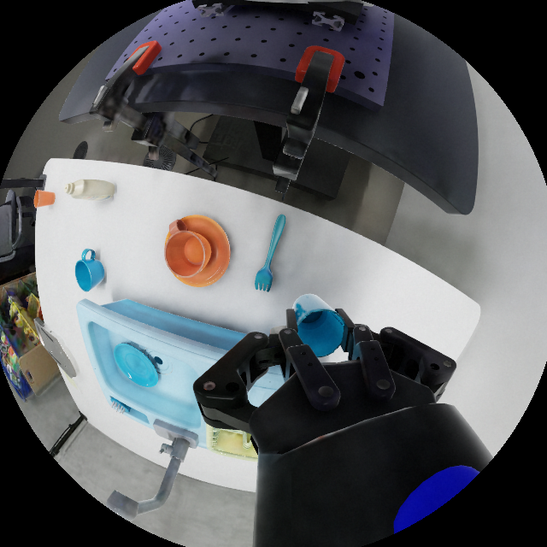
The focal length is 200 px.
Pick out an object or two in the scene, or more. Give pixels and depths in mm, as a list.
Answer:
- blue mug [87,276]: 262 mm
- cream toy [95,191]: 195 mm
- blue plate [123,354]: 266 mm
- blue toy sink [102,332]: 230 mm
- blue toy fork [265,279]: 264 mm
- orange cup [182,266]: 247 mm

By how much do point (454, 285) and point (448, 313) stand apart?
228 millimetres

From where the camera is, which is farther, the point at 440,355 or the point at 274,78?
the point at 274,78

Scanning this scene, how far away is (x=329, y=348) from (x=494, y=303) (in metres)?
0.497

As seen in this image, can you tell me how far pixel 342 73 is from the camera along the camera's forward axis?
95 mm

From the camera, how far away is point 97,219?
9.88 inches

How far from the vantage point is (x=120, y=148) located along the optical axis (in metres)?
0.771

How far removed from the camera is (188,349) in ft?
0.636

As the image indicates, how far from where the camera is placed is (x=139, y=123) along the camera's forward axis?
0.142 metres

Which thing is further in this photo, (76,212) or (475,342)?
(475,342)

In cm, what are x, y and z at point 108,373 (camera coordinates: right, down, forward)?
(-30.4, 18.4, 24.3)

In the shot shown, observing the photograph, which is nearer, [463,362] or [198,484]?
[463,362]

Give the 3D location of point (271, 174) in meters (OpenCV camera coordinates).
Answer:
(-0.008, -0.355, 0.652)

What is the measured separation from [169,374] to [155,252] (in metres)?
0.206

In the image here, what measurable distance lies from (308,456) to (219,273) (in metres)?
0.248

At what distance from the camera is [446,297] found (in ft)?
0.898

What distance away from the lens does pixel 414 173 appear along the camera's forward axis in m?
0.125

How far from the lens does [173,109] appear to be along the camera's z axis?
0.433 ft
